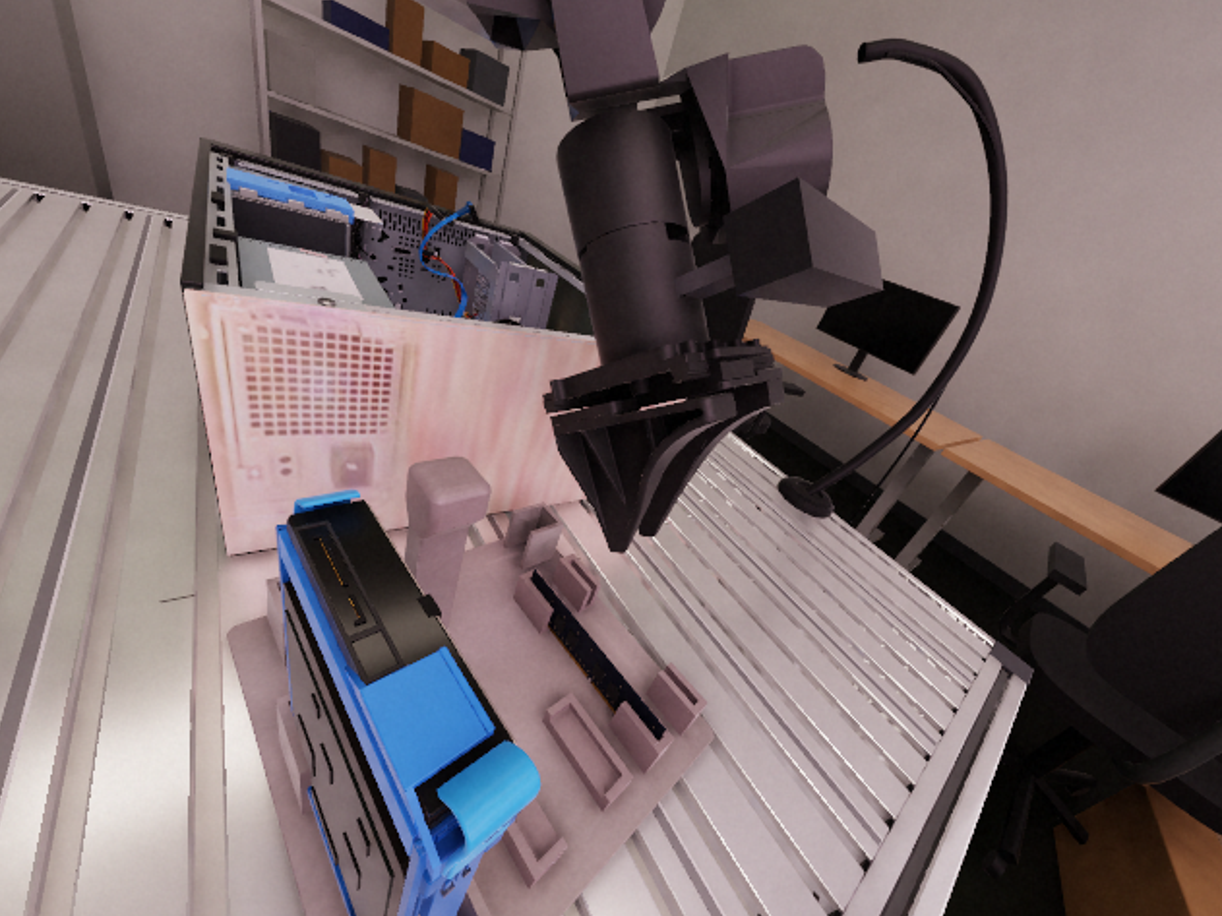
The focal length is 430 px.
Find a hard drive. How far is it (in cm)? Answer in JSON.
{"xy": [359, 680], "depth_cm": 10.6}
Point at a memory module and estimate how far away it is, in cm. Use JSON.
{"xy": [574, 634], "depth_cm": 28.9}
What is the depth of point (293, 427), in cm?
25.5
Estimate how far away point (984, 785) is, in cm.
33.7
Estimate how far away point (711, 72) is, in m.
0.17
